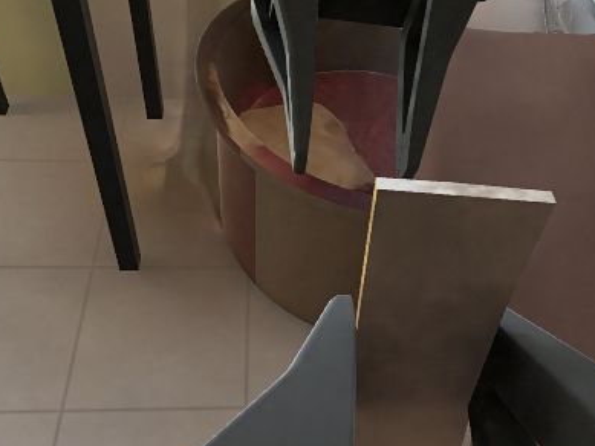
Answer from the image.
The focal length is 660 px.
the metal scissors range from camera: 17.5 inches
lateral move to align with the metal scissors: right by 5.5 inches
